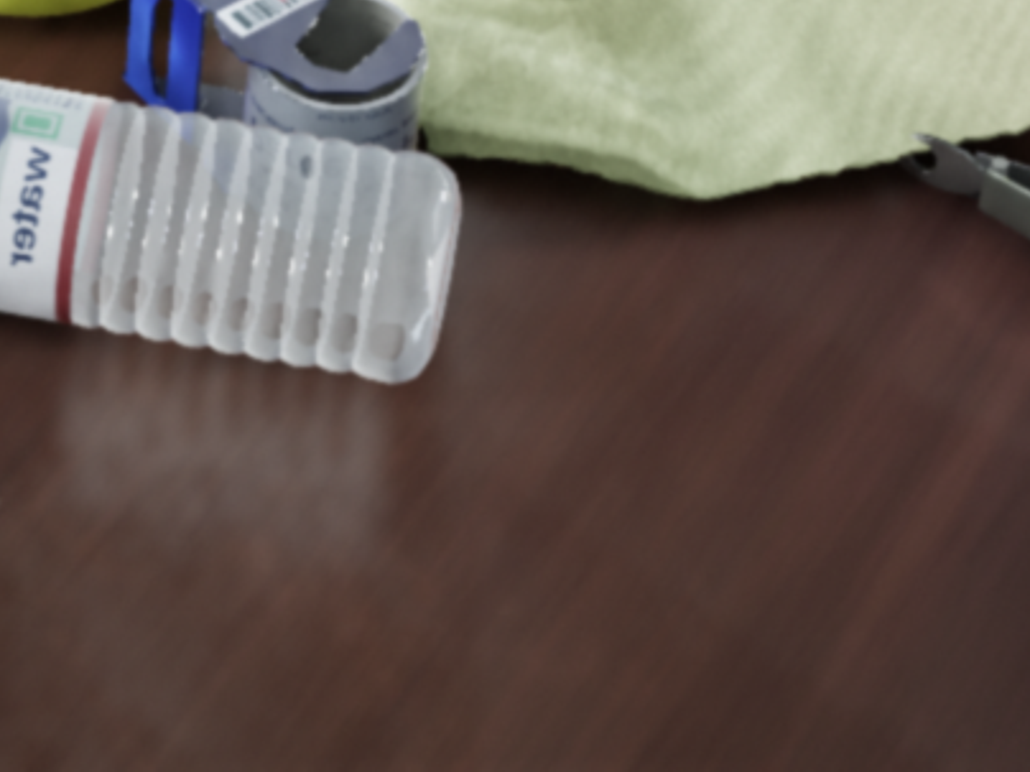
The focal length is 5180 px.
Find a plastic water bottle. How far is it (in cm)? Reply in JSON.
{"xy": [151, 266], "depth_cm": 140.4}
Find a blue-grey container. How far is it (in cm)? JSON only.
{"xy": [330, 59], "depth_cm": 148.8}
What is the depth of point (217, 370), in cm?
143.9
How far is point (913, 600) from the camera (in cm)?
140.0
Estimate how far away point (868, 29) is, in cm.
150.8
